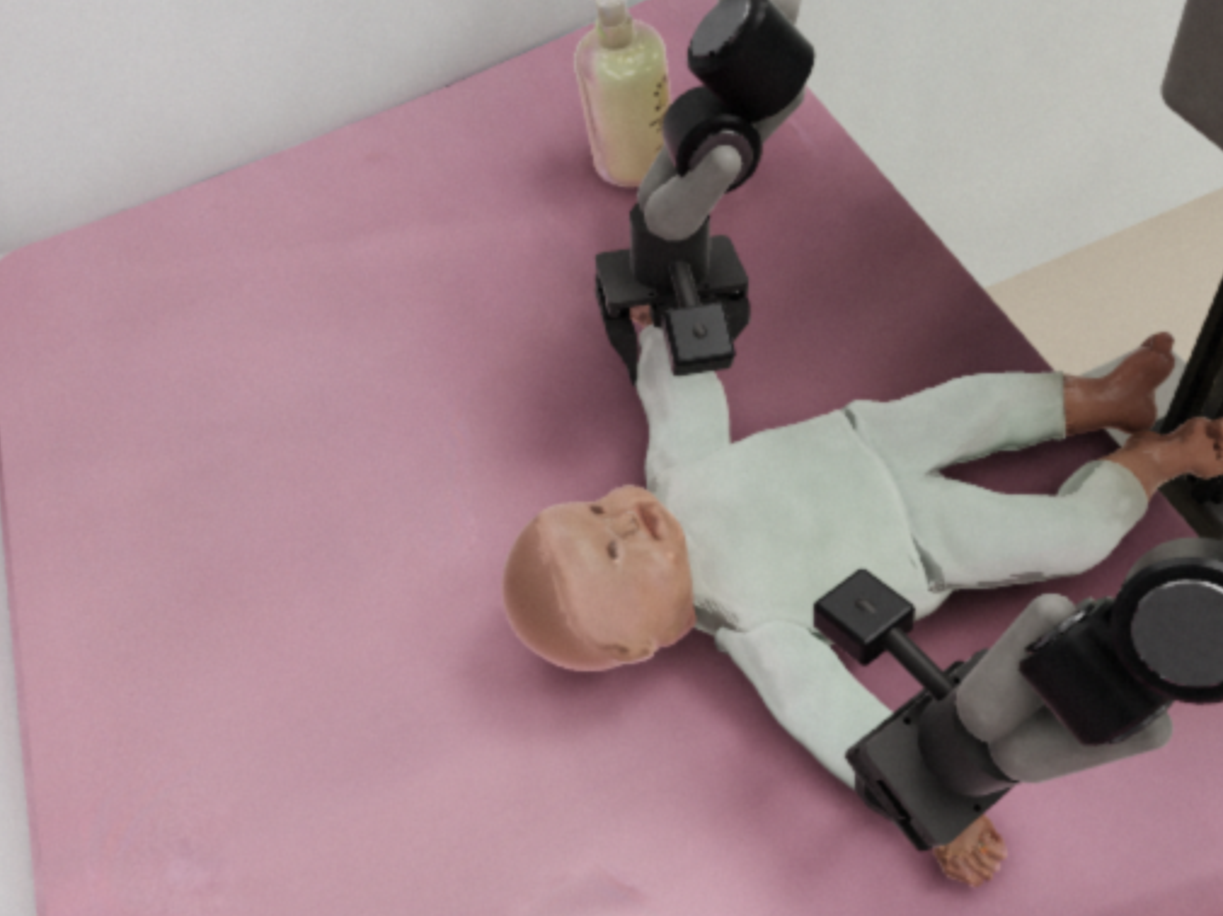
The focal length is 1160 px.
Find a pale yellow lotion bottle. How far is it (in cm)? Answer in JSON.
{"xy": [618, 90], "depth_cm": 99.9}
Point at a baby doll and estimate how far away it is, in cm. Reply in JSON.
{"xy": [722, 568], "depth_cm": 77.6}
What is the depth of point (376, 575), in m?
0.901
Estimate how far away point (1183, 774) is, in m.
0.713
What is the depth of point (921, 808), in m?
0.622
